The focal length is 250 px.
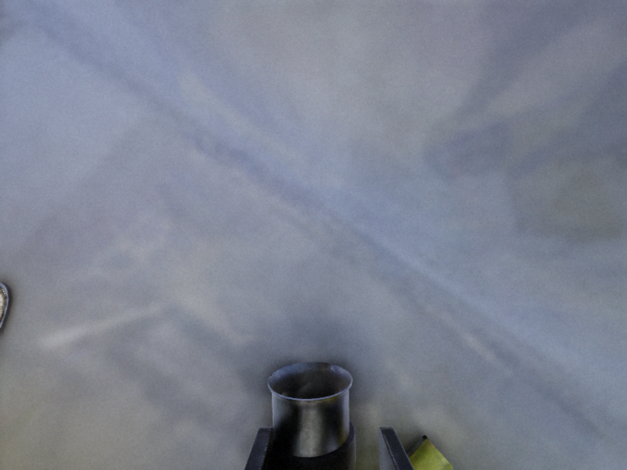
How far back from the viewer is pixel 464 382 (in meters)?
0.150

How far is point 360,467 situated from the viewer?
0.141 meters

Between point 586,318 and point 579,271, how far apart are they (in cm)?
3.5

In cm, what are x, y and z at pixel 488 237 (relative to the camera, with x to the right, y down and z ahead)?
(6.6, 0.1, 9.5)

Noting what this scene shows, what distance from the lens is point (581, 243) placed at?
7.4 cm

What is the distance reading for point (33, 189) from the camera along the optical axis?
6.10 inches

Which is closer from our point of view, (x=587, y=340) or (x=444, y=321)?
(x=587, y=340)

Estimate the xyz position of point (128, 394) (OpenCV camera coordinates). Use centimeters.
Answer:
(-10.3, 8.9, 14.1)

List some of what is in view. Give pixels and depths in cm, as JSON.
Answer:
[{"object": "small cylinder", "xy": [302, 393], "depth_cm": 14.3}]

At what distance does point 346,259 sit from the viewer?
6.17 inches

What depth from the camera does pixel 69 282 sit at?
148 millimetres

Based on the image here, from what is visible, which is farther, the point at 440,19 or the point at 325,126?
the point at 325,126

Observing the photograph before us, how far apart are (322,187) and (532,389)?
0.172 metres

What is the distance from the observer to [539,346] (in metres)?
0.139

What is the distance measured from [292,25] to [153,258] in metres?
0.141

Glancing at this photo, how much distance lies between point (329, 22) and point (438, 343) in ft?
0.540

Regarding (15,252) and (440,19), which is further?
(15,252)

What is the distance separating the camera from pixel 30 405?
0.138 meters
